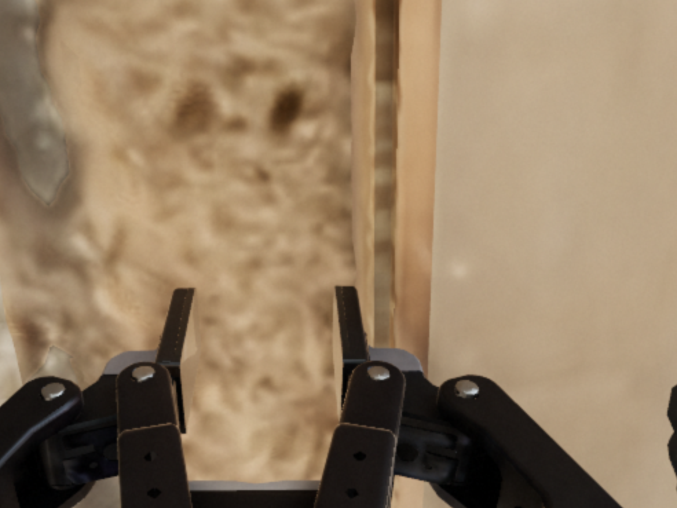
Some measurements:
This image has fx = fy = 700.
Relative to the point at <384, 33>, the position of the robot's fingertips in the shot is lower.
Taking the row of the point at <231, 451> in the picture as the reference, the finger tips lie above it.
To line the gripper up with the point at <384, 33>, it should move 1 inch to the right and 3 inches up.
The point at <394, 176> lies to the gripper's right.
